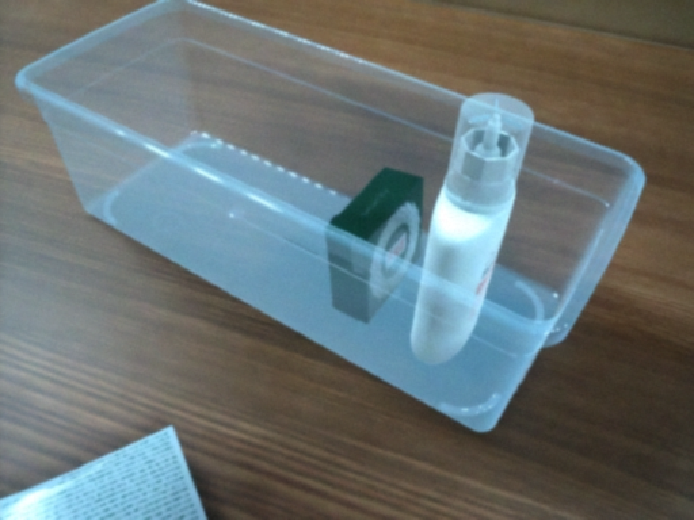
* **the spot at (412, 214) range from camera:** 13.5 inches
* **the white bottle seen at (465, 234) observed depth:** 10.2 inches
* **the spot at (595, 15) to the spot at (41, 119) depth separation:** 5.0 inches
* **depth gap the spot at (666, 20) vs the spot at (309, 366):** 10.2 inches
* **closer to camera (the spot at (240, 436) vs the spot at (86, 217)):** The spot at (240, 436)
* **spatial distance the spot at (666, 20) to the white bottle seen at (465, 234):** 18.4 inches
